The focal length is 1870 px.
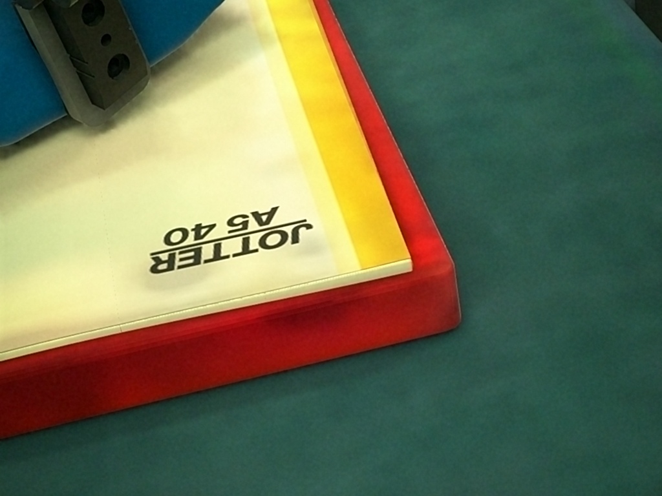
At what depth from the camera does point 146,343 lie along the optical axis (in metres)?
0.377

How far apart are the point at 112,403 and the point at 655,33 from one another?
47.2cm

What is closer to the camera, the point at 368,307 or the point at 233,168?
the point at 368,307

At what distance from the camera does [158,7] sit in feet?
1.470

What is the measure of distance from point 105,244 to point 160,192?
21mm

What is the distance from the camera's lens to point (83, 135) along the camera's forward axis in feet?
1.460

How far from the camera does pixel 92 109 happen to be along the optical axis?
0.437m

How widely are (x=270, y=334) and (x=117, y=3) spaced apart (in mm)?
91

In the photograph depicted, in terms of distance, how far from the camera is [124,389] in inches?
15.01

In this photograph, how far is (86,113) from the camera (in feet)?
1.432

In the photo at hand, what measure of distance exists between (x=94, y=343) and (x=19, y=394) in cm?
1.8

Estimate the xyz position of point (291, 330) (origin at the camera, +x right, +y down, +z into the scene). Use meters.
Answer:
(-0.008, 0.017, 0.382)

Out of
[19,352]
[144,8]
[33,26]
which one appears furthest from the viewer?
[144,8]

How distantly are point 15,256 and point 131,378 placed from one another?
45 millimetres

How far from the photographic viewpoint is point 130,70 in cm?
43.2

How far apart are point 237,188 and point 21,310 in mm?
58

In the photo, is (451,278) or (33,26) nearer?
(451,278)

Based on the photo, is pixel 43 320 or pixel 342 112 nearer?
pixel 43 320

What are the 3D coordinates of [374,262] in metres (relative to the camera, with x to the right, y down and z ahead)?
(0.009, 0.003, 0.383)

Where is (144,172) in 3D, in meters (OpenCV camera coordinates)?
(-0.043, -0.017, 0.427)

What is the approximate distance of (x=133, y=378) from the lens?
380 millimetres

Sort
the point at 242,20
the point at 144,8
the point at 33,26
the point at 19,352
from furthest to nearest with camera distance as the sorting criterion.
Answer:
the point at 242,20 > the point at 144,8 > the point at 33,26 > the point at 19,352

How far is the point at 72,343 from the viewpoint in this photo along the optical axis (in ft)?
1.246
